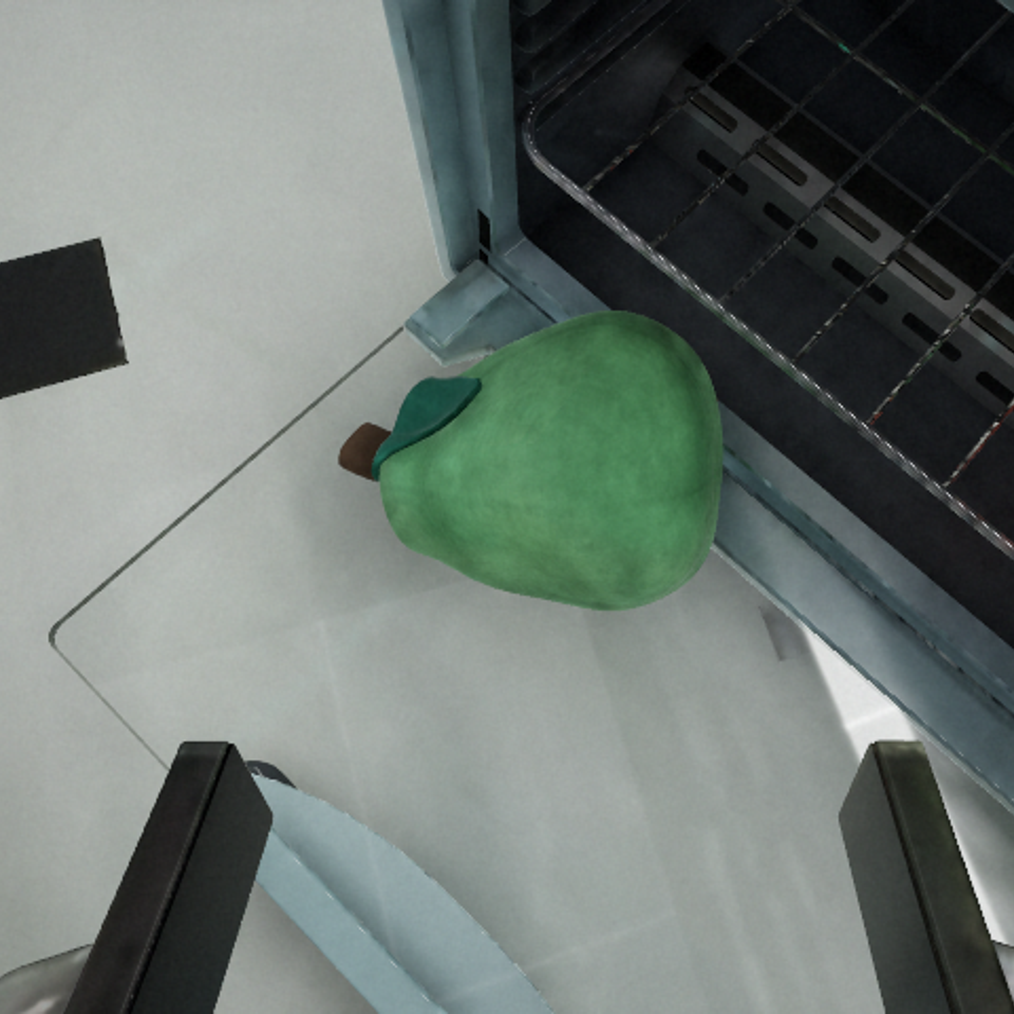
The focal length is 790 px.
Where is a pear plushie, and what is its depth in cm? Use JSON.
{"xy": [634, 486], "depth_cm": 15.3}
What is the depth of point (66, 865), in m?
0.217
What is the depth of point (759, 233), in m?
0.238
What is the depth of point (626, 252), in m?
0.233
